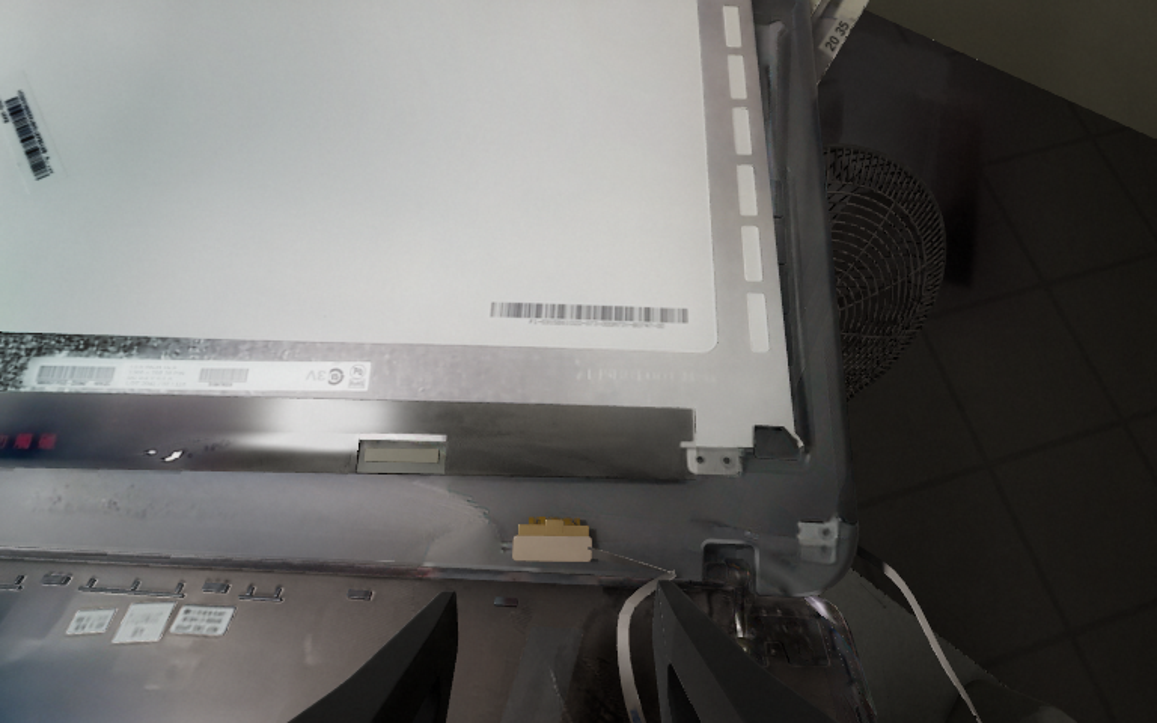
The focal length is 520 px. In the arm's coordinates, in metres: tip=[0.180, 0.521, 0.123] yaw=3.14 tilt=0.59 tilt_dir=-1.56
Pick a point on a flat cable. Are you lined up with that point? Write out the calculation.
Flat cable: pixel (636, 598)
Spot straight below the gripper: (558, 577)
Offset right in the picture ~ 0.022 m
Offset up in the picture ~ -0.004 m
Picture right, in the arm's axes = (cos(yaw), sin(yaw)) = (cos(3.14), sin(3.14)) = (-1.000, 0.002)
Picture up, in the arm's axes = (-sin(yaw), cos(yaw)) = (-0.002, -1.000)
Move = offset right * picture right + offset up * picture up = 0.022 * (-1.000, 0.002) + (-0.004) * (-0.002, -1.000) = (-0.022, 0.004) m
New position = tip + move = (0.180, 0.521) + (-0.022, 0.004) = (0.158, 0.525) m
Distance to move = sqrt((-0.022)**2 + 0.004**2) = 0.022 m
Lined up (within 0.02 m)? 0.022 >= 0.02, so no
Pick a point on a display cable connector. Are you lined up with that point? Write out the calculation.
Display cable connector: pixel (567, 539)
Spot straight below the gripper: (558, 577)
Offset right in the picture ~ 0.002 m
Offset up in the picture ~ 0.011 m
Picture right, in the arm's axes = (cos(yaw), sin(yaw)) = (cos(3.14), sin(3.14)) = (-1.000, 0.002)
Picture up, in the arm's axes = (-sin(yaw), cos(yaw)) = (-0.002, -1.000)
Move = offset right * picture right + offset up * picture up = 0.002 * (-1.000, 0.002) + 0.011 * (-0.002, -1.000) = (-0.002, -0.011) m
New position = tip + move = (0.180, 0.521) + (-0.002, -0.011) = (0.178, 0.510) m
Distance to move = sqrt((-0.002)**2 + (-0.011)**2) = 0.011 m
Lined up (within 0.02 m)? 0.011 < 0.02, so yes
